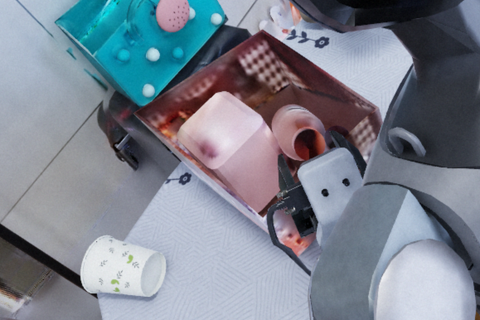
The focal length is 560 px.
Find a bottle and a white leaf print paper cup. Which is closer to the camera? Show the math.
Bottle: at (304, 143), depth ≈ 59.7 cm
White leaf print paper cup: at (120, 260), depth ≈ 67.6 cm
Depths: 59.7 < 67.6
Answer: bottle
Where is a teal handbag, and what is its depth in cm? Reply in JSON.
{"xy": [123, 9], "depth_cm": 125.1}
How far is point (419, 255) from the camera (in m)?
0.287
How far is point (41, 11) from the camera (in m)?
1.162
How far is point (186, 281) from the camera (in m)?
0.695
